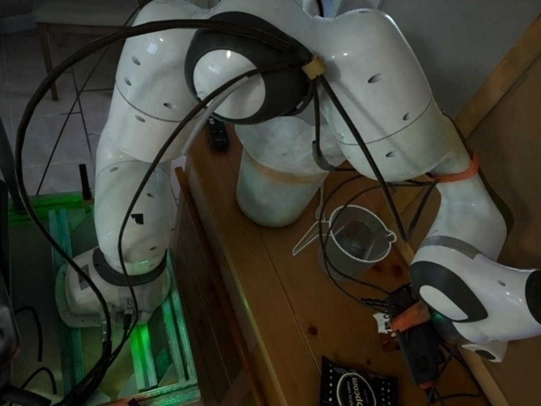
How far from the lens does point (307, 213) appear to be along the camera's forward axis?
1.052 meters

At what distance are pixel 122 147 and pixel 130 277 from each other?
32.3cm

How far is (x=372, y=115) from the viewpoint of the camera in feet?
1.421

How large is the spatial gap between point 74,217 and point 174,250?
2.409 ft

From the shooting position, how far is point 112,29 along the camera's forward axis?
2.044m

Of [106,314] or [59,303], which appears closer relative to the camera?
[106,314]

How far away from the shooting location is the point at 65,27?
1981 mm

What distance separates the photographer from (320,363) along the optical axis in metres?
0.842

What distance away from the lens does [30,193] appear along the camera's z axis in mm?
1907

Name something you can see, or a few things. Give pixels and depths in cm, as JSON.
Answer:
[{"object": "white bucket", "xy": [254, 188], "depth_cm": 91.3}]

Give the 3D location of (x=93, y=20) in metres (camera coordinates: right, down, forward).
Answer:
(-0.780, -0.801, 1.972)

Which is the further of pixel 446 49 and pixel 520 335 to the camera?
pixel 446 49

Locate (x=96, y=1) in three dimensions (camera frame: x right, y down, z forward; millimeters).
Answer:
(-775, -900, 2000)

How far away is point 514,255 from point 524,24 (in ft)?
1.361

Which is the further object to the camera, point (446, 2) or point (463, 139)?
point (446, 2)

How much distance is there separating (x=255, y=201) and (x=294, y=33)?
56.0 centimetres

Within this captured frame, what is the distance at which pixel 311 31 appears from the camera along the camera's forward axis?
0.424 metres

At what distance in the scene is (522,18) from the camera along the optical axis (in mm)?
806
